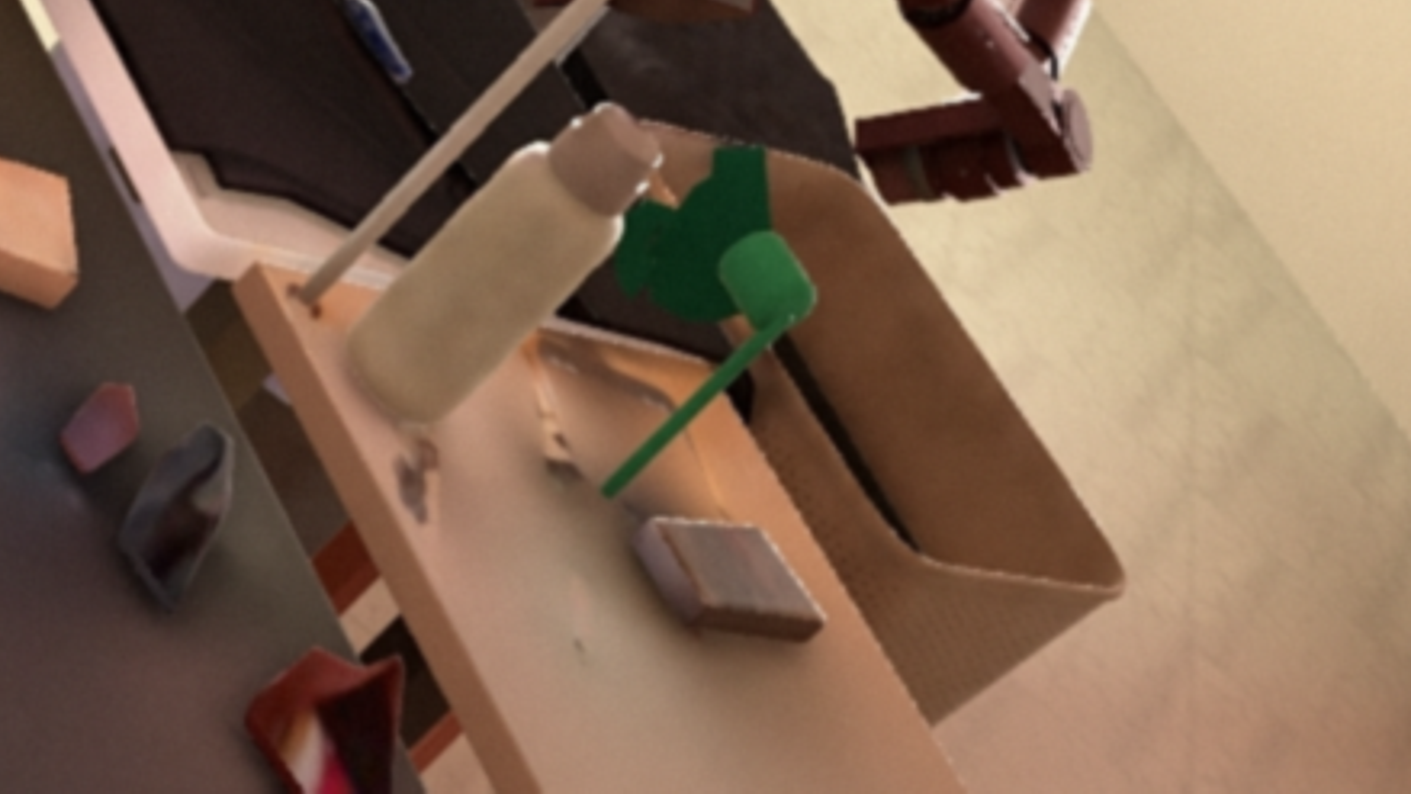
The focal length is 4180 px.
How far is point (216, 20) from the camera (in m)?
2.955
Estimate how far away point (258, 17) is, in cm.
300.5
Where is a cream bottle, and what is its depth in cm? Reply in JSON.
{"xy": [538, 261], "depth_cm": 266.7}
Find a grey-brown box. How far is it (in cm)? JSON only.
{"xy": [740, 580], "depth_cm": 282.6}
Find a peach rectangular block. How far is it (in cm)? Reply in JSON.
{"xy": [8, 226], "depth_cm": 256.9}
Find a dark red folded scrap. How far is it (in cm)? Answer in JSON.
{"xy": [329, 731], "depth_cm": 241.1}
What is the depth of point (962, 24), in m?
2.920
